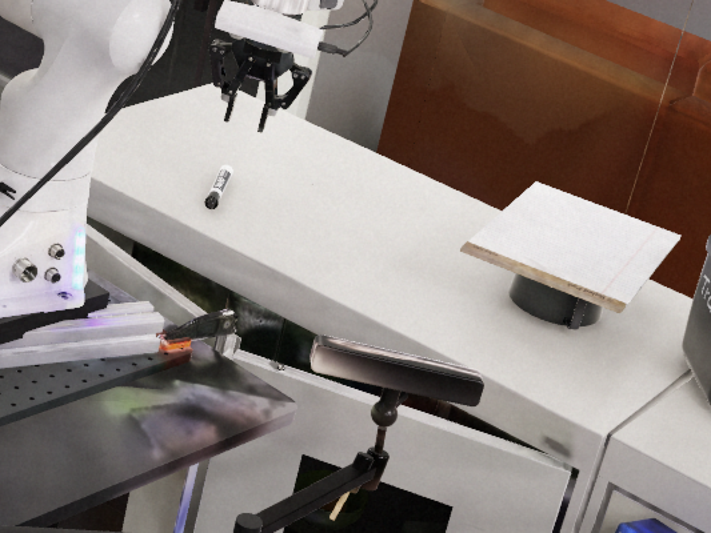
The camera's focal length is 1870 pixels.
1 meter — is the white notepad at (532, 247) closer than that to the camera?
nope

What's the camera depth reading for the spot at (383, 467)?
about 1.90 meters

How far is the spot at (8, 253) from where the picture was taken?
about 2.02 meters

